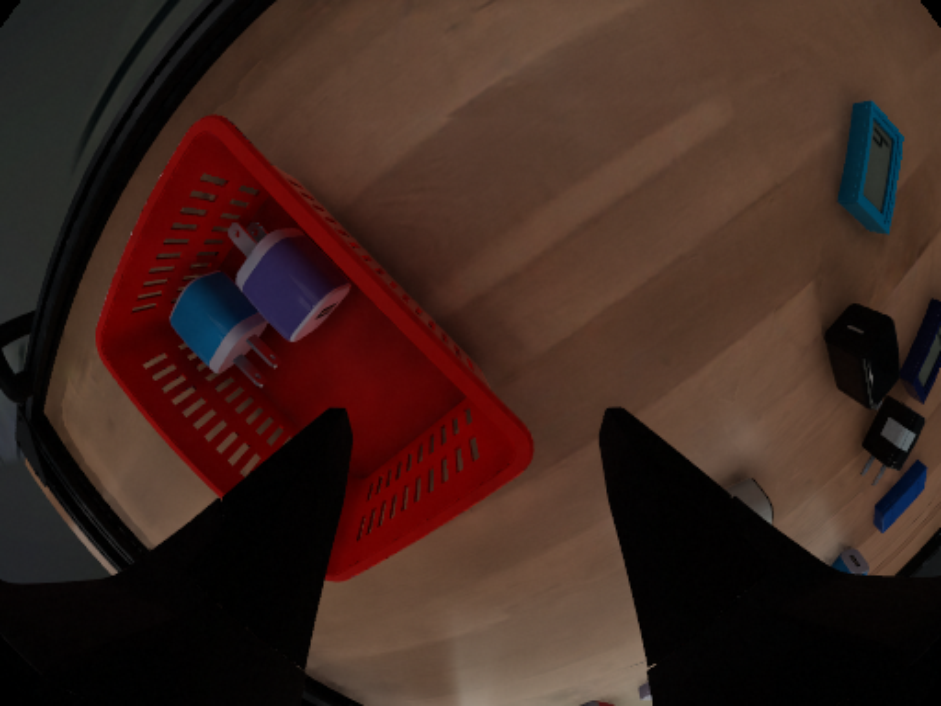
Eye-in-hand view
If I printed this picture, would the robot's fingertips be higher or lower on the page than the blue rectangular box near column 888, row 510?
Higher.
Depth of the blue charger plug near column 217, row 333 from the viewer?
About 13 cm.
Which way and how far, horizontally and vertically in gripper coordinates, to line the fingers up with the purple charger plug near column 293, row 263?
6 cm to the left, 2 cm up.
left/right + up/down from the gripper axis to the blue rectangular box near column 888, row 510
33 cm to the right, 13 cm down.
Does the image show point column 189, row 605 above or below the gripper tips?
Below.
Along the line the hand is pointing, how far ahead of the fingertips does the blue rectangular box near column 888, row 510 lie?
About 1 cm.
